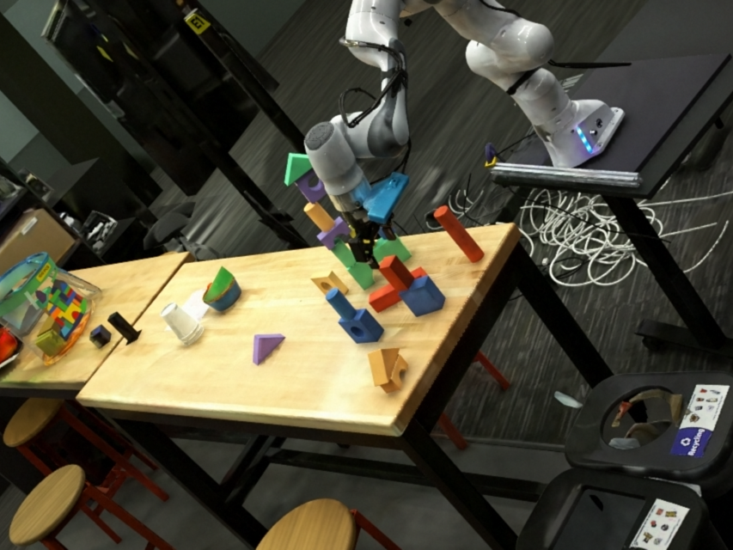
Pixel (567,180) lies at roughly 2.56 metres from the camera.
Relative to the camera, the upright red block seen at (394,278) sits at a depth of 2.26 metres.
As the crow flies, the red cylinder seen at (455,232) to the upright red block seen at (394,278) is 0.18 metres.
From the viewpoint of this photo, the red cylinder seen at (455,232) is 2.29 metres away.
Pixel (572,445) has a depth from the camera of 2.38 metres.
The depth of pixel (732,410) is 2.17 metres.
